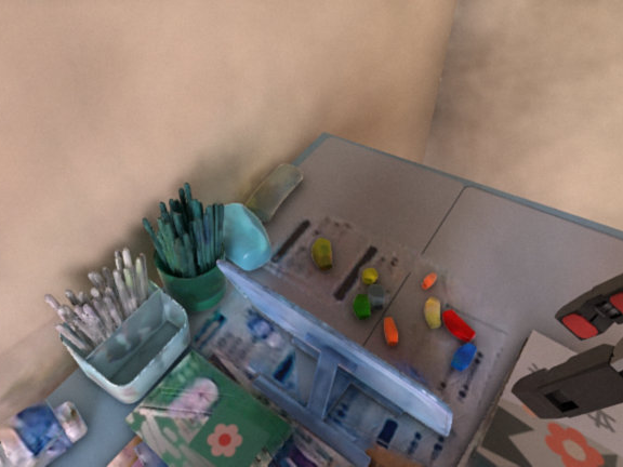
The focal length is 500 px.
1. Where along the depth axis is the blue book stand at pixel 372,370, counting from the camera?
roughly 55.1 centimeters
2. How far from the desk organiser at pixel 114,367 is the green notebook at pixel 225,412?
roughly 17.8 centimeters
3. What's the camera's distance to the desk organiser at pixel 114,367?
roughly 69.9 centimeters
4. Which sits in front relative to the camera, the red toy at pixel 456,322 or the green notebook at pixel 225,412?
the green notebook
5. In terms of distance to the camera, which is greater: pixel 474,101 or pixel 553,408?
pixel 474,101
6. Work out how far pixel 535,47 is from the camera's viewpoint.
roughly 163.8 centimeters
7. How far would I have to move to get from the blue book stand at pixel 372,370 to pixel 561,182 in a straight line?
roughly 161.2 centimeters
8. Depth-wise, which is further back, pixel 611,129 or pixel 256,435?
pixel 611,129
